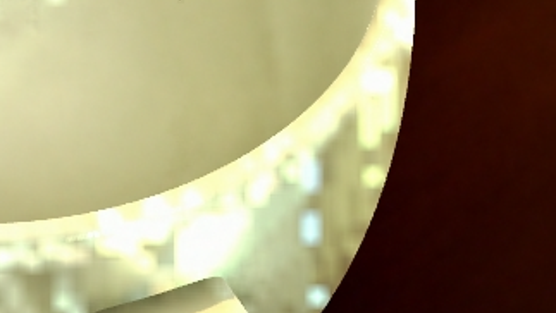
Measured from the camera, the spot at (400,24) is 54.7 cm away.
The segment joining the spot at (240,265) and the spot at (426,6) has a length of 12.0 cm.
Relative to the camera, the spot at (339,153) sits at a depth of 54.0 cm.
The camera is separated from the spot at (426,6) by 64.9 cm.
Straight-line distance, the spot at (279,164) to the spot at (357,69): 1.8 cm.
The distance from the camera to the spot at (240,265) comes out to 53.8 cm.
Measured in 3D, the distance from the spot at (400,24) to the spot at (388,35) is 0.3 cm.
